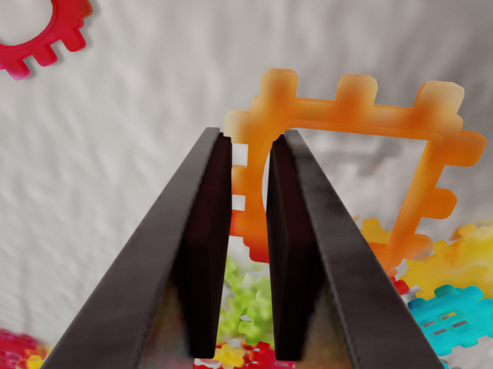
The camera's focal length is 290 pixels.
Q1. how to center the jaws on the cyan window tile located at <480, 327>? left or right, up or down, how much
Measure in cm.
A1. Right 12.5 cm; down 10.9 cm.

Q2. How far is the cyan window tile located at <480, 327> from where the picture was taken (cm)?
A2. Approximately 15.8 cm.

